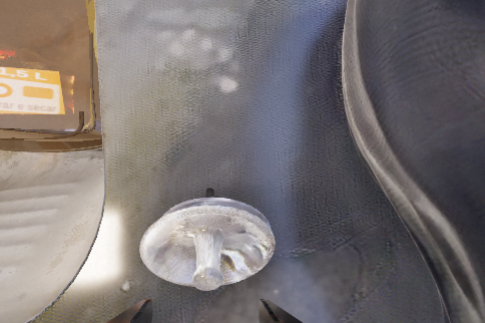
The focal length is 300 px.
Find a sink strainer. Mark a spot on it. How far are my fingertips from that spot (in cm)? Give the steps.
Where the fingertips would meet: at (205, 309), depth ~ 8.2 cm
Sink strainer: at (197, 233), depth ~ 13.0 cm
Ahead = object depth - fingertip depth = 13.0 - 8.2 = 4.8 cm
Right of the fingertips ~ -0.4 cm
Down from the fingertips ~ -0.6 cm
Straight-line distance = sqrt(ahead**2 + right**2 + down**2) = sqrt(4.8**2 + (-0.4)**2 + (-0.6)**2) = 4.9 cm
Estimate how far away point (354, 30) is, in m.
0.14
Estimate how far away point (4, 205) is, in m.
0.31
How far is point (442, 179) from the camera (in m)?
0.10
